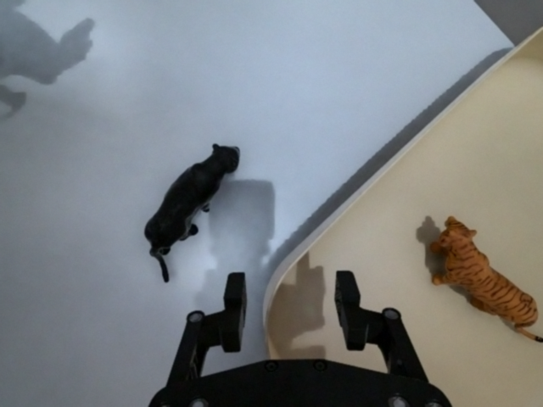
Measure the straight-line distance from the black panther toy at (180, 203) to the point at (428, 253).
It comes to 20.3 centimetres.
What's the camera depth reading for the point at (47, 227)?
Maybe 26.0 centimetres.
So how far away from us is the orange tiger toy at (472, 267) in this picture?
It's roughly 23.8 centimetres from the lens.
Next, the distance between the point at (439, 64) and the orange tiger toy at (472, 267).
Roughly 18.5 centimetres.
Depth reading at the black panther toy at (180, 203)?
The depth is 22.0 centimetres.
